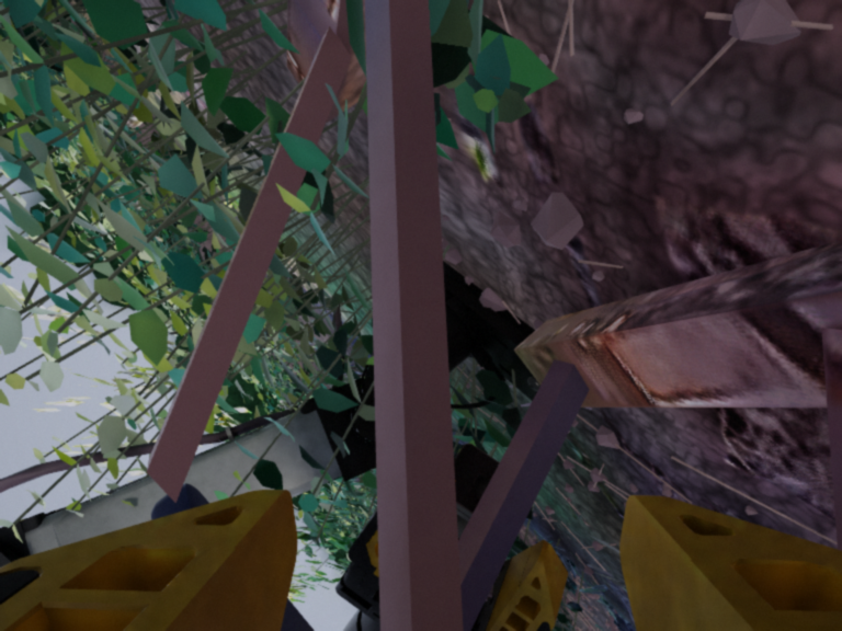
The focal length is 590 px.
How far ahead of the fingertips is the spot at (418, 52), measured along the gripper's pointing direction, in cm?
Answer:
7.5
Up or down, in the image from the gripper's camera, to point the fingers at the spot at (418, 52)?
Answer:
up
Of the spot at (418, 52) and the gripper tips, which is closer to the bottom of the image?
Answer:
the gripper tips
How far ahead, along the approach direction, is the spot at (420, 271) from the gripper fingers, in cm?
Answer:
4.0
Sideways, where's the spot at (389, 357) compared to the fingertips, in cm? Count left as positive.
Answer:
+1.3
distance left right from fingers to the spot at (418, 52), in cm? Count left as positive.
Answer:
+0.9
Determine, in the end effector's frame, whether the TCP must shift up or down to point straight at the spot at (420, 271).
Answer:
up
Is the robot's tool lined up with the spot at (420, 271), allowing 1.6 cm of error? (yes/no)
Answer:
no
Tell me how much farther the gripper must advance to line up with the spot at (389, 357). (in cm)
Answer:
3.1
